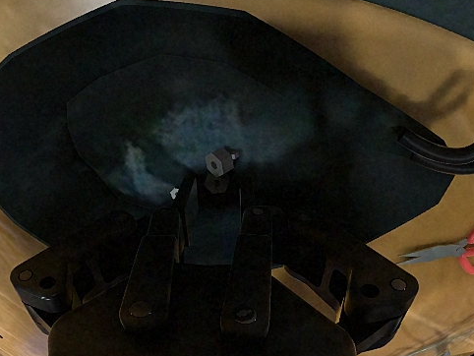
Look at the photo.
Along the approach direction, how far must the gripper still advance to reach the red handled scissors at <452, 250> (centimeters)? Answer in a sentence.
To be level with the red handled scissors at <452, 250>, the gripper must still advance 1.4 centimeters.
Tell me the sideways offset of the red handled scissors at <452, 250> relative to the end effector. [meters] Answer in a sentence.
Lining my fingers up with the red handled scissors at <452, 250> takes a sideways move of 0.203 meters right.
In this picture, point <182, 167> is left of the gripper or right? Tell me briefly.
Point <182, 167> lies to the gripper's left.
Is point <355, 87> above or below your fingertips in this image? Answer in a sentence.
Point <355, 87> appears above the fingertips in the image.
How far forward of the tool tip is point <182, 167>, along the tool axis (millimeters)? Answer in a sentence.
In the gripper's forward direction, the gap from the tips to point <182, 167> measures 9 millimeters.
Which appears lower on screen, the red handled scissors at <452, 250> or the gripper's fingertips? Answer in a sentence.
The red handled scissors at <452, 250> is lower in the image.
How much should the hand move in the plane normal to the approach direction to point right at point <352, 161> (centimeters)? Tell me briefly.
Move 8.0 centimeters right and 1.6 centimeters up.
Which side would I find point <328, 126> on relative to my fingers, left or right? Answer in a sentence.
From the hand's current position, point <328, 126> is to the right.
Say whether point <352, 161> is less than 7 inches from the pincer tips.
Yes.
